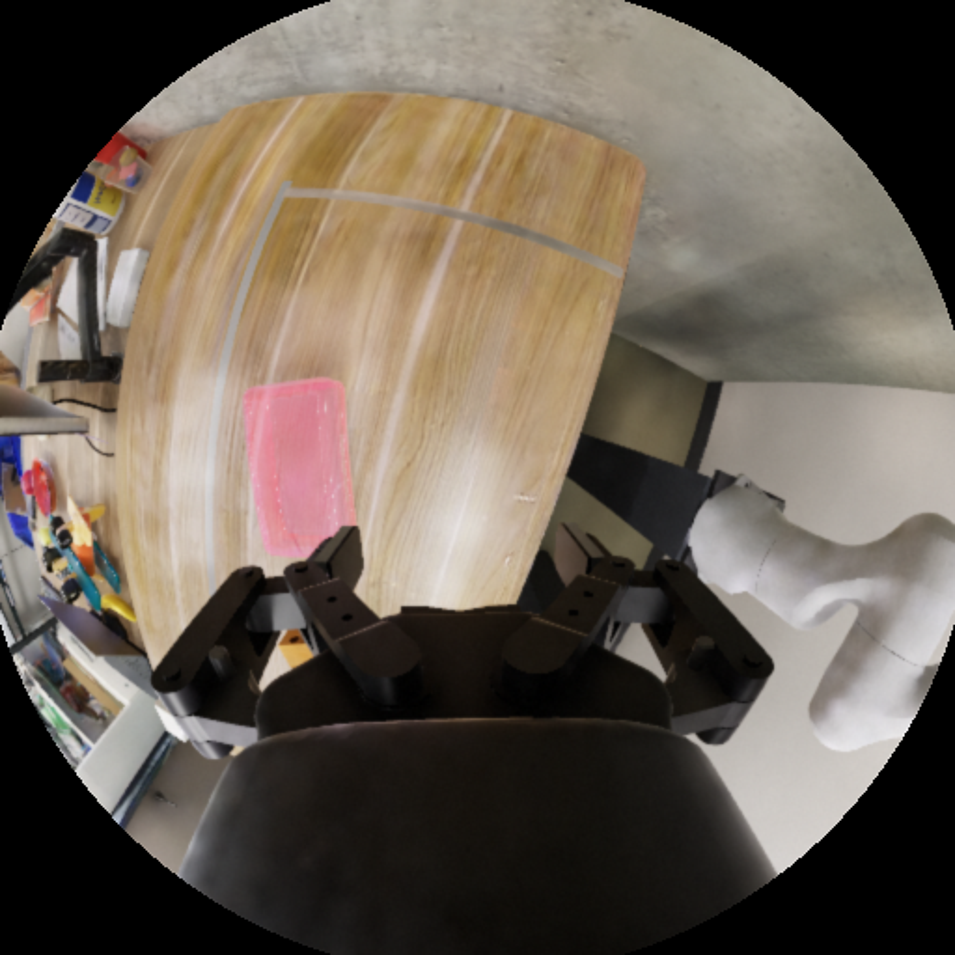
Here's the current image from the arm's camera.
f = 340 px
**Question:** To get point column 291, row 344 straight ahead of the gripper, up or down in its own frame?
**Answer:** up

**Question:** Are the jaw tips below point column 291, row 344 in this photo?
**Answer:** yes

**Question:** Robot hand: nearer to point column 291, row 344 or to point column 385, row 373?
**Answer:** point column 385, row 373

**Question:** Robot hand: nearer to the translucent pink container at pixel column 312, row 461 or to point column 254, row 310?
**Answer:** the translucent pink container at pixel column 312, row 461

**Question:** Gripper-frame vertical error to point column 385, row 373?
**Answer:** up by 9.1 cm

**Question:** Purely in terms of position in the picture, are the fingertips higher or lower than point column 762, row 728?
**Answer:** higher

